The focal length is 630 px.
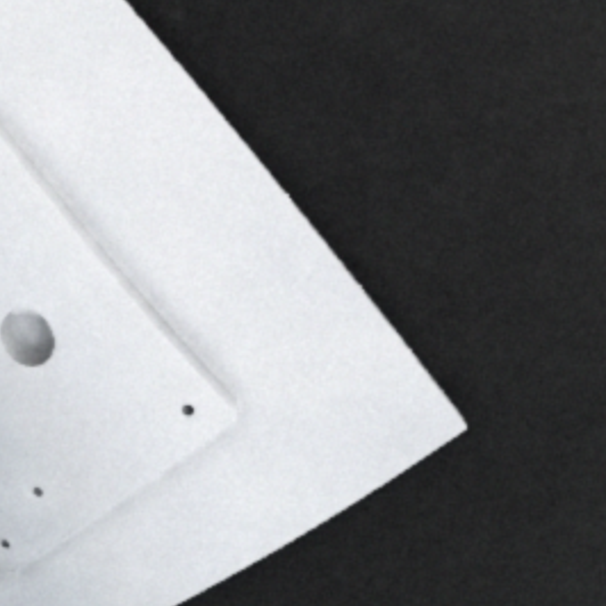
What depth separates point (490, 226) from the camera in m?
0.173

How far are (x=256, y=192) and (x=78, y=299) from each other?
2.21 inches

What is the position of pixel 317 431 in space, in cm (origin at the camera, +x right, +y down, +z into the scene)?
(0.4, 3.8, 18.5)

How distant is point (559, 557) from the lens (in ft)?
0.678

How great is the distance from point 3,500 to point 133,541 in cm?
4.6

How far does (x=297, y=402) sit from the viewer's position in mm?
182

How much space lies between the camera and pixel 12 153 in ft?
0.504

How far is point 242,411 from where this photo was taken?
0.183 meters

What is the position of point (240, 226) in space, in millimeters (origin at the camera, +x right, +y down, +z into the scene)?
(-17, -20, 167)

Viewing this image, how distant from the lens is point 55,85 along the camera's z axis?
15.6 centimetres

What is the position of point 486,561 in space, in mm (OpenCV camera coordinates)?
(66, 92, 207)

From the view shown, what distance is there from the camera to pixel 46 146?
16.1 cm

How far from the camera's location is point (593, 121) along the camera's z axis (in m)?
0.163

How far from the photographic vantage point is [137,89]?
6.17 inches
